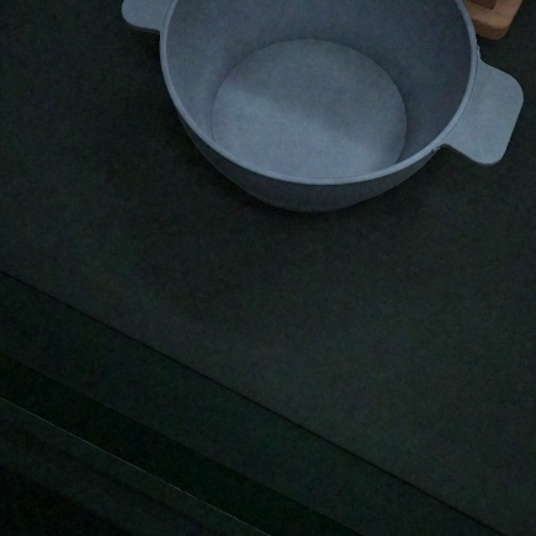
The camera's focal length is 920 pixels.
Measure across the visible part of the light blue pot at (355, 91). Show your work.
Actual size: about 13.1 cm
Edge pixels: (164, 78), (513, 78)
Apparent size = 513 - 164 = 349 px
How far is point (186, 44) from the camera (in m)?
0.374
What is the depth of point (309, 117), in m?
0.394
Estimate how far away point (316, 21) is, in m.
0.403
